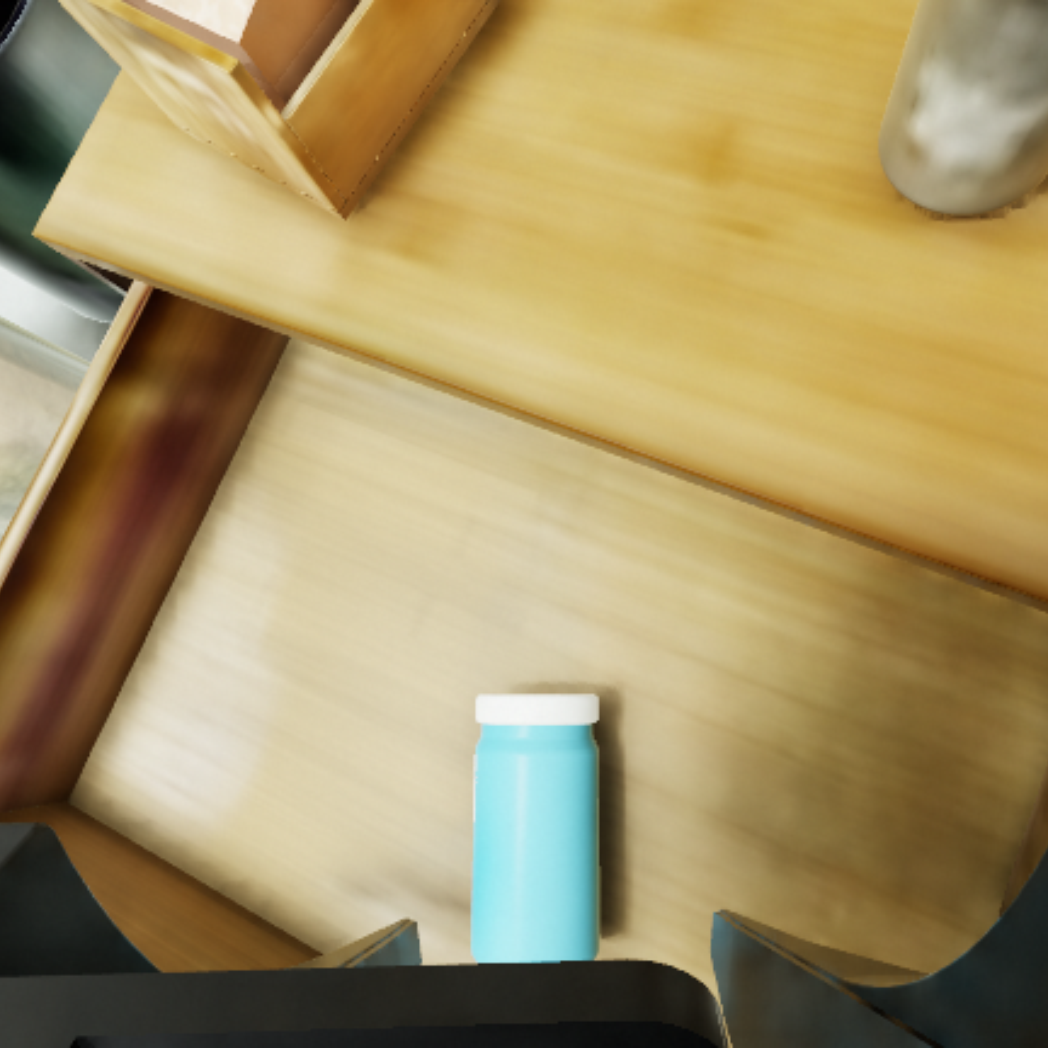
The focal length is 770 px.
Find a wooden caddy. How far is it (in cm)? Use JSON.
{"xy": [384, 90], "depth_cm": 21.6}
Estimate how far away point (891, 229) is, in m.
0.197
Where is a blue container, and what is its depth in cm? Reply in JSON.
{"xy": [532, 770], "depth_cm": 24.3}
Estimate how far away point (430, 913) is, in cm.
28.0
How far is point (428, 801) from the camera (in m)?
0.289
